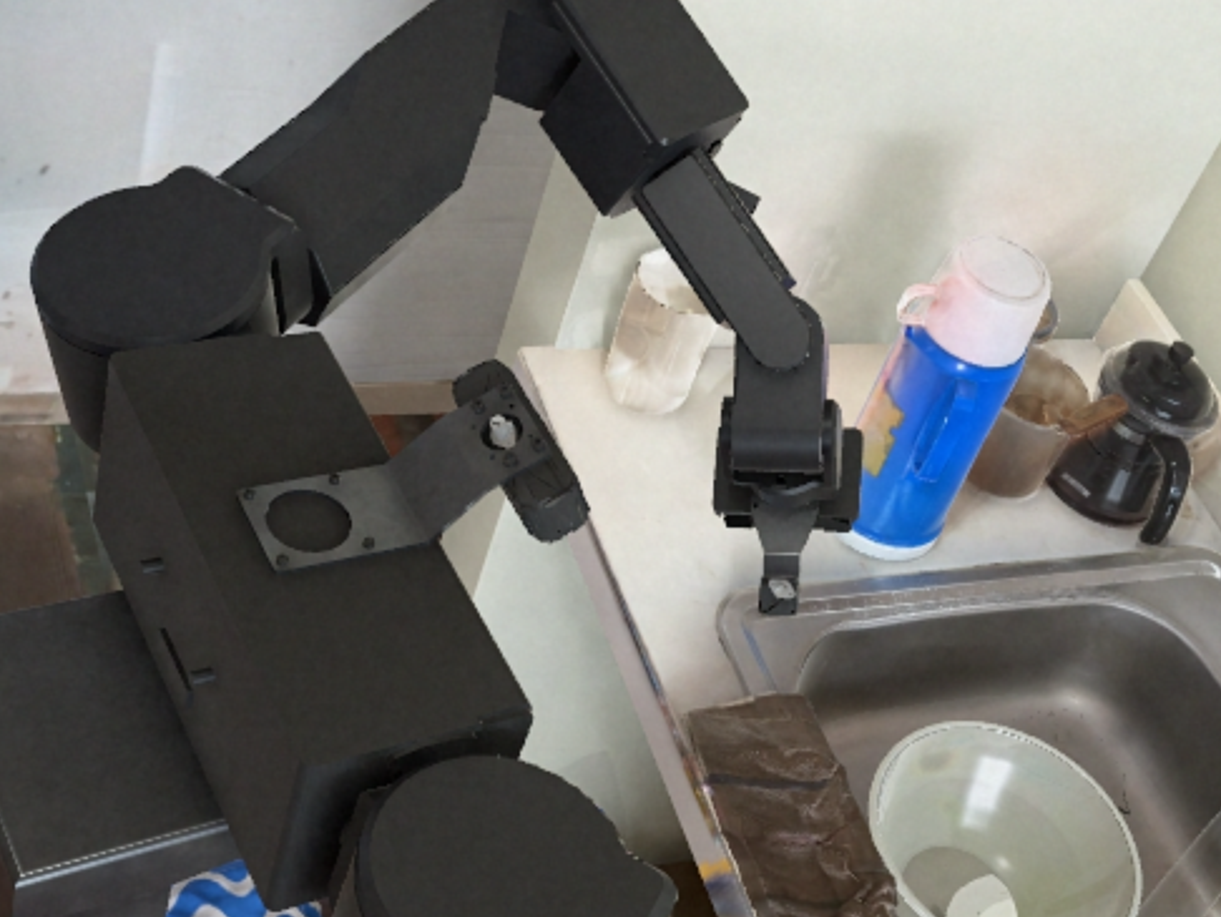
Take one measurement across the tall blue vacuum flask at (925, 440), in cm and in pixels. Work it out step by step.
Real size: about 10.4 cm
Edge pixels: (862, 409), (972, 464)
Apparent size = sqrt((972 - 862)^2 + (464 - 409)^2) = 123 px
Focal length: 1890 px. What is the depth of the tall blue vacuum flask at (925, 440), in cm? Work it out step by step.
Depth = focal length * real size / apparent size = 1890 * 10.4 / 123 = 159.8 cm
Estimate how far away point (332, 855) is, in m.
0.863
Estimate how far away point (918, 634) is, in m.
1.655
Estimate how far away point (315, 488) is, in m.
0.902
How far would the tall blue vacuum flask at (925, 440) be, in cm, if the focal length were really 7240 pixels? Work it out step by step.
Depth = focal length * real size / apparent size = 7240 * 10.4 / 123 = 612.2 cm
